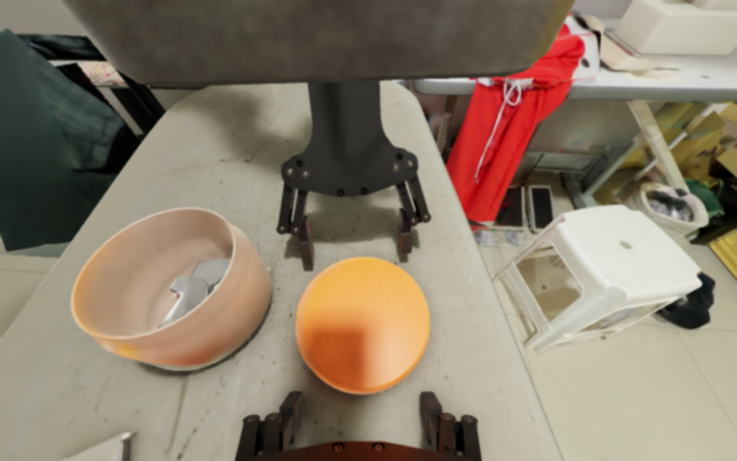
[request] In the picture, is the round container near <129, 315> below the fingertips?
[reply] No.
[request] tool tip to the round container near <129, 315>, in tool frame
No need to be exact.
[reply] From the current fingertip position, the round container near <129, 315> is reached by moving 15 centimeters left, 5 centimeters up and 1 centimeter forward.
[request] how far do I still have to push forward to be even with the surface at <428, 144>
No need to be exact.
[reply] For the fingertips to be even with the surface at <428, 144>, the arm must advance 13 centimeters.
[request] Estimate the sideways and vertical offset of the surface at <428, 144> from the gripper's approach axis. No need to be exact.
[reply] Aligning the claw with the surface at <428, 144> in the end effector's frame takes 7 centimeters right and 22 centimeters up.
